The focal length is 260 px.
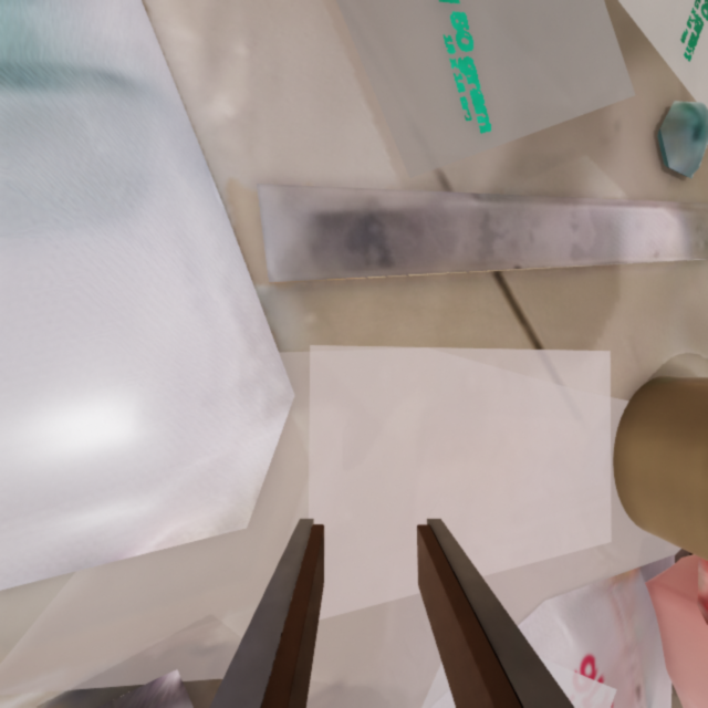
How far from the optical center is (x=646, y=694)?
5.60 inches

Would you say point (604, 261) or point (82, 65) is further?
point (604, 261)

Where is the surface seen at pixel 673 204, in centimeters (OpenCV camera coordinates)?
(19.8, -9.3, 16.0)

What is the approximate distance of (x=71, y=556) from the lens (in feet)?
0.254

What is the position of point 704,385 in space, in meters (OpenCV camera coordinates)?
(0.181, 0.016, 0.133)

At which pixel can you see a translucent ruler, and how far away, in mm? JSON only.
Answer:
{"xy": [545, 239], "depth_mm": 132}

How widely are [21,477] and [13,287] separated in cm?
5.1

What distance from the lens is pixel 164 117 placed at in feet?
0.269

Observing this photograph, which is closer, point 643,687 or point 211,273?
point 211,273

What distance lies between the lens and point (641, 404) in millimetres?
144

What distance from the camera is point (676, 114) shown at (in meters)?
0.153

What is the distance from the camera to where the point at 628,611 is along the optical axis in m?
0.141

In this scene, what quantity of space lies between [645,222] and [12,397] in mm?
290

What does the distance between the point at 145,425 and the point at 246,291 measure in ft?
0.169

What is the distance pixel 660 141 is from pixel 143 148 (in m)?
0.269

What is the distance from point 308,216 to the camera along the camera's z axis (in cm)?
9.9

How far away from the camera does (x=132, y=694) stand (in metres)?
0.075

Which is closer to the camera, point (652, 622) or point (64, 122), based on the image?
point (64, 122)
